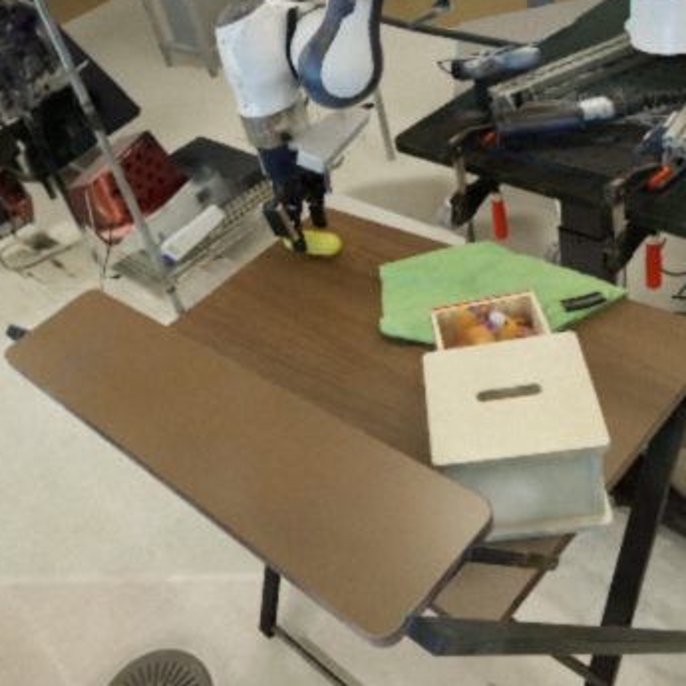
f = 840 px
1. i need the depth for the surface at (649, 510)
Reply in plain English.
The surface at (649, 510) appears at a camera distance of 995 millimetres.
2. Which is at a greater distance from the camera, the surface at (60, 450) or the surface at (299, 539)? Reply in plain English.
Of the pair the surface at (60, 450) and the surface at (299, 539), the one farther out is the surface at (60, 450).
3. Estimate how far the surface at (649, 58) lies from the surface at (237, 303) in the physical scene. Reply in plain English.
The distance separating the surface at (237, 303) and the surface at (649, 58) is roughly 750 millimetres.
